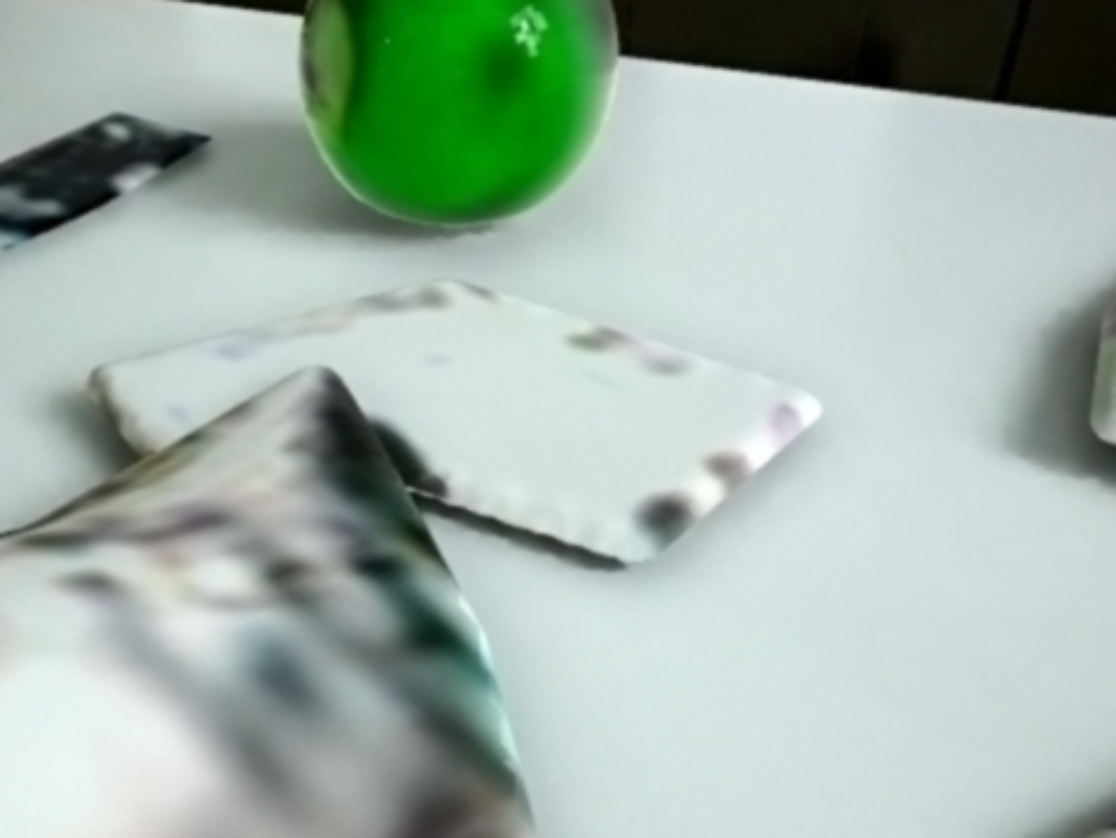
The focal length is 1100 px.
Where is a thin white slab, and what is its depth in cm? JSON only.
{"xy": [457, 422], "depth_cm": 16.7}
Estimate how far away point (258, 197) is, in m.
0.25
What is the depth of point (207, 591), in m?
0.12
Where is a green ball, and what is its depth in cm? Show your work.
Position in the image: (506, 24)
Opposite edges: (297, 56), (617, 56)
Size in pixels = 617 − 297 = 320 px
True size ≈ 6.2 cm
Depth = focal length × true size / size in pixels = 1100 × 6.2 / 320 = 21.3 cm
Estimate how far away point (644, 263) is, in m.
0.22
